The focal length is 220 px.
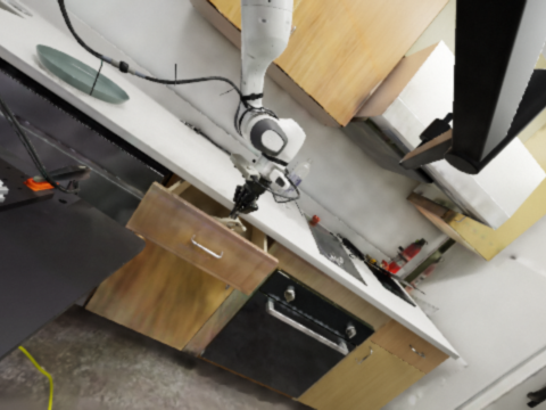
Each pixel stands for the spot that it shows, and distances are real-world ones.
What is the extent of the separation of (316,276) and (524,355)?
1119 millimetres

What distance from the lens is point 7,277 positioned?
0.31 meters

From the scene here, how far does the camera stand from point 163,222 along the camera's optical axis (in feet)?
2.27

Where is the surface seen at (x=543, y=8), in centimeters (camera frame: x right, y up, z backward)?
(8.7, 6.3, -6.8)

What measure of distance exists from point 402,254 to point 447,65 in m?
1.20

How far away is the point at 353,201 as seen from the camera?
151.0 cm

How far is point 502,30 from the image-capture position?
7.0 centimetres

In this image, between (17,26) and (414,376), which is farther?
(414,376)

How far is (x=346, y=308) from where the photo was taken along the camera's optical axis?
1034 mm

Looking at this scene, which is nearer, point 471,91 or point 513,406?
point 471,91

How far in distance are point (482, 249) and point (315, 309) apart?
109.5 cm

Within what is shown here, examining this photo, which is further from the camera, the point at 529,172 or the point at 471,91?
the point at 529,172

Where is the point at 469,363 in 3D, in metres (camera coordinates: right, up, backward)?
(1.083, -0.875, -1.185)

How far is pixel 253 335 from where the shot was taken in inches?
40.97

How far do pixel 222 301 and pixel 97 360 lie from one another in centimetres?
54.2

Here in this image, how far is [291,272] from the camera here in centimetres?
95.6

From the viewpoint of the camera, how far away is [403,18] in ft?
2.87
